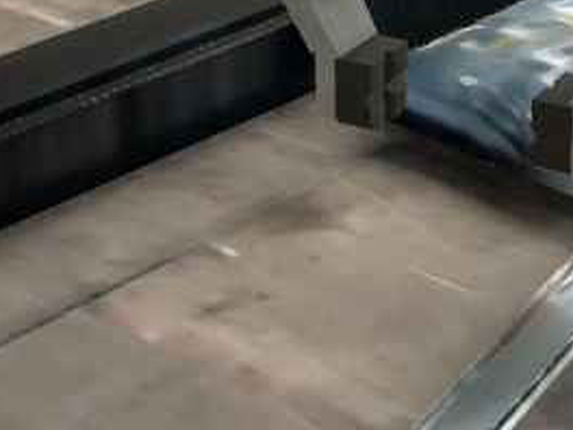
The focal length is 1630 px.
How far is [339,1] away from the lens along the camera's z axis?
0.374m

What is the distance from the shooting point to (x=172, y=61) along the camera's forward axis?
1.799ft

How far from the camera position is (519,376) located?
1.393ft

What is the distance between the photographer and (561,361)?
0.427m

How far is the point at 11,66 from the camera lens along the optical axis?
1.799 ft

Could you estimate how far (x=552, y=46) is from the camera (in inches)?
22.28

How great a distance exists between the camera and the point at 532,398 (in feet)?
1.360

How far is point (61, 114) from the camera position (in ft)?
1.678

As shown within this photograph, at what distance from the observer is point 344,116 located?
1.229ft
